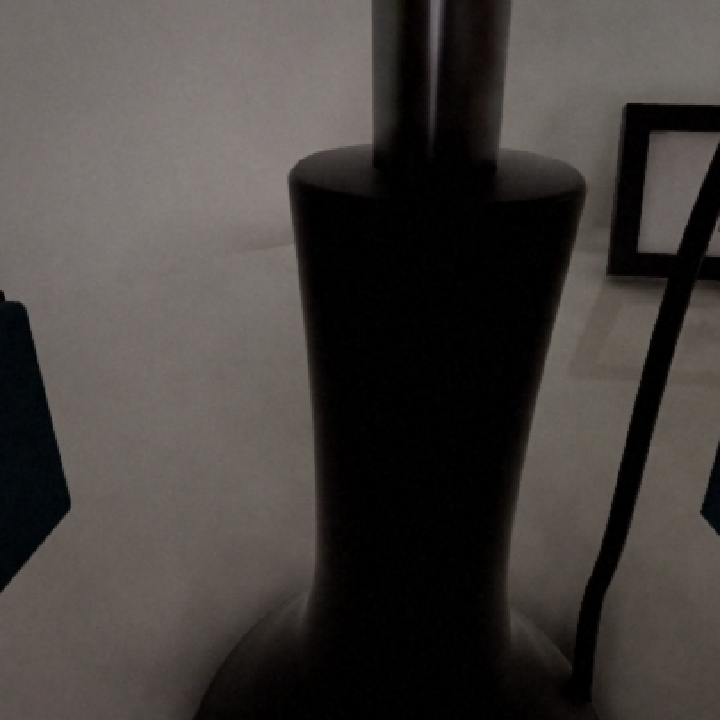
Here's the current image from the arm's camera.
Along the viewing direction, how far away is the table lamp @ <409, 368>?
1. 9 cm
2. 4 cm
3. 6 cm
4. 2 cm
3. 6 cm
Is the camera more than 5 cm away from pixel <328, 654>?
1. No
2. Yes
2. Yes
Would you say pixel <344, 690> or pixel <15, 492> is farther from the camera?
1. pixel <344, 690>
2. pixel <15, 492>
1. pixel <344, 690>
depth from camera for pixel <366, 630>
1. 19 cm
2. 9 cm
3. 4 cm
2. 9 cm
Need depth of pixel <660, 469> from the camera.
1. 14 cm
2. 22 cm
2. 22 cm
